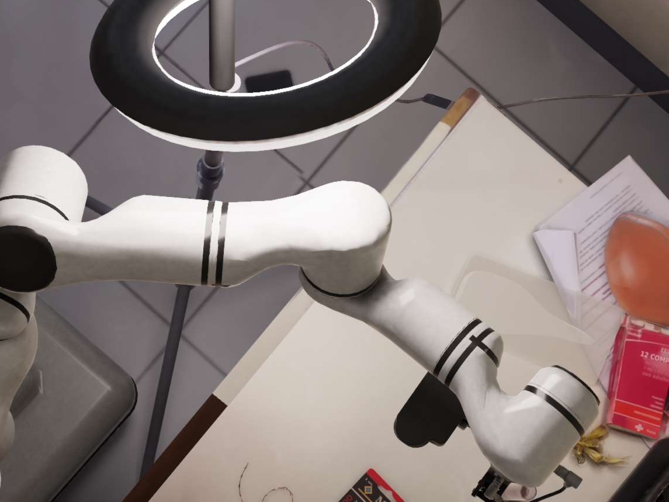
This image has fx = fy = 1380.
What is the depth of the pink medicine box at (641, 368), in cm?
161.8
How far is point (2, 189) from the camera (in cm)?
109.3
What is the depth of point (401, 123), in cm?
258.6
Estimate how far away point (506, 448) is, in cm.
102.6
